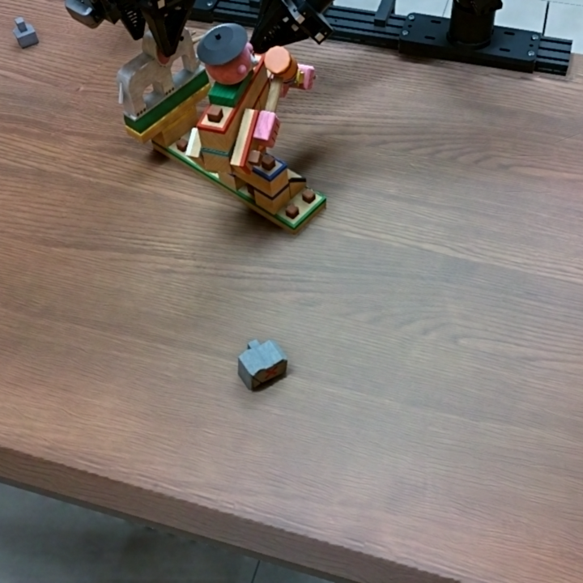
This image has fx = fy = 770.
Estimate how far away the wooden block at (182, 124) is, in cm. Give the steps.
Actual size ~ 6.6 cm
Opposite edges: (158, 143), (197, 114)
Apparent size = sqrt((197 - 158)**2 + (143 - 114)**2) = 49 px
Depth = focal length * actual size / apparent size = 770 * 6.6 / 49 = 103.7 cm
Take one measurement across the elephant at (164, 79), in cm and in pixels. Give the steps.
Actual size ~ 9.0 cm
Opposite edges: (141, 49), (182, 103)
Apparent size = sqrt((182 - 141)**2 + (103 - 49)**2) = 68 px
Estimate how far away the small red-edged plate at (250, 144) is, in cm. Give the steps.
Actual size ~ 6.7 cm
Opposite edges: (242, 173), (259, 113)
Apparent size = sqrt((259 - 242)**2 + (173 - 113)**2) = 62 px
Depth = focal length * actual size / apparent size = 770 * 6.7 / 62 = 83.2 cm
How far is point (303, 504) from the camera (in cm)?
75.3
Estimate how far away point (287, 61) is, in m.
0.81
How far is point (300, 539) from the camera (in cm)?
73.3
